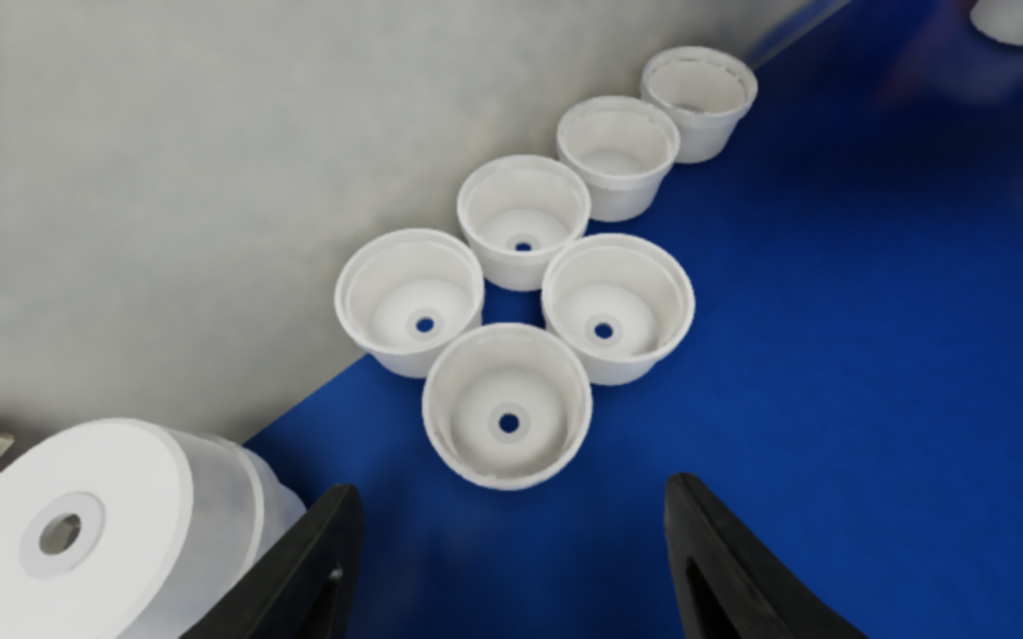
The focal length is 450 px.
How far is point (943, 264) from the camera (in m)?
0.188
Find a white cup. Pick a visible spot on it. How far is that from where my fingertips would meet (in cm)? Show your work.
Where the fingertips would meet: pixel (513, 495), depth ≈ 9.8 cm
White cup: pixel (493, 363), depth ≈ 16.2 cm
Forward = object depth - fingertip depth = 16.2 - 9.8 = 6.4 cm
Right of the fingertips ≈ -0.7 cm
Down from the fingertips ≈ -2.3 cm
Distance = sqrt(forward^2 + right^2 + down^2) = sqrt(6.4^2 + (-0.7)^2 + (-2.3)^2) = 6.8 cm
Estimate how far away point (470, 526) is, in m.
0.144
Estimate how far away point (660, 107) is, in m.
0.196
